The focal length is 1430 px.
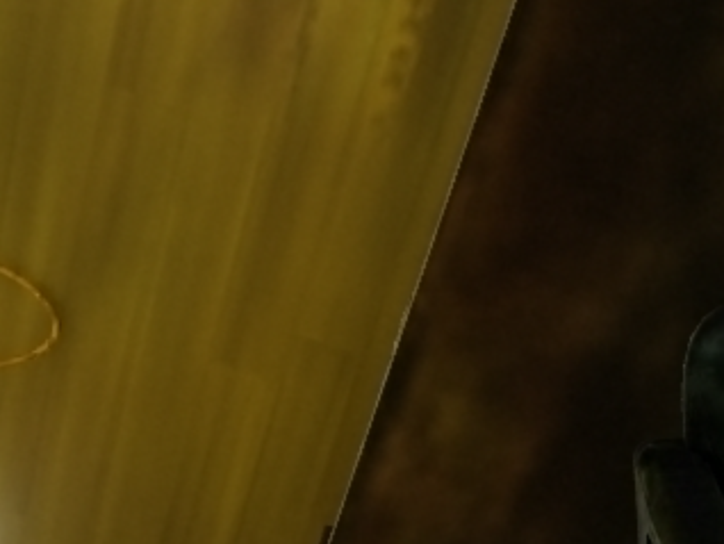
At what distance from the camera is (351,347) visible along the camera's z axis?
1.083 m

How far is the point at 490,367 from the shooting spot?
0.658ft

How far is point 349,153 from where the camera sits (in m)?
1.014

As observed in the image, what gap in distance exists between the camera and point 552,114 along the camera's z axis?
0.599 feet

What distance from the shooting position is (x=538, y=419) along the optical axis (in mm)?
203

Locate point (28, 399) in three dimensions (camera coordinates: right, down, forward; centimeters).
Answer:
(-26.3, 10.2, 115.2)

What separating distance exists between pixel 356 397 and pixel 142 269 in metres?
0.187

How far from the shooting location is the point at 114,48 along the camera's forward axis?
3.307ft

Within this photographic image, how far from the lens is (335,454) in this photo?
3.705 feet

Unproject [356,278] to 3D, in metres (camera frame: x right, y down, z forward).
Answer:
(-0.004, 0.006, 1.057)

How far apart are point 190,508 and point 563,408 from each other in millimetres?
1005

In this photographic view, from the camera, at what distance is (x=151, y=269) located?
42.57 inches

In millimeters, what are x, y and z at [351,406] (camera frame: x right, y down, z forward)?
(-8, 104, 1107)

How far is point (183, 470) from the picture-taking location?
1.160 meters
